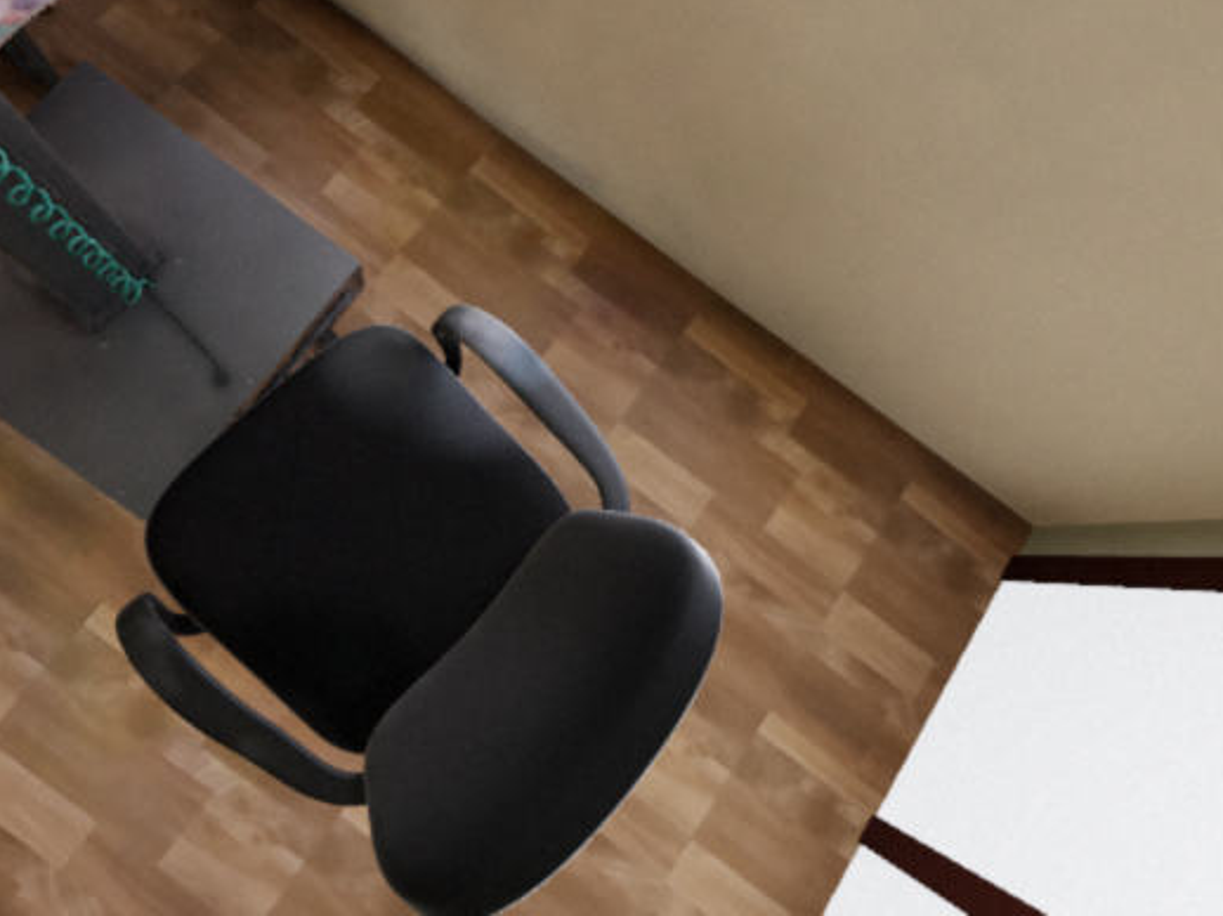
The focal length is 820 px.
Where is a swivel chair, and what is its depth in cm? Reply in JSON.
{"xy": [572, 690], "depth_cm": 78.5}
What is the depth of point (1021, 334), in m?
1.46
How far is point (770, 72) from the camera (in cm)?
130.5
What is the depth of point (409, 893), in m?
0.71
